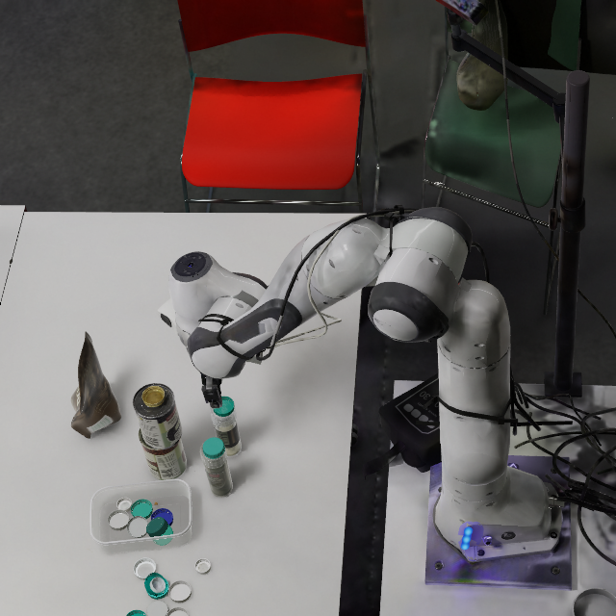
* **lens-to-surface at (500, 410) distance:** 231 centimetres
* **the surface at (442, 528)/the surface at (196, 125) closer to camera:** The surface at (442, 528)
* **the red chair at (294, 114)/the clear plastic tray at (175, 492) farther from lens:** The red chair
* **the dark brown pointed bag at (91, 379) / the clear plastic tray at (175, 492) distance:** 26 centimetres
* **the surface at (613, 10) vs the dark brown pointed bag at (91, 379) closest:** The dark brown pointed bag at (91, 379)
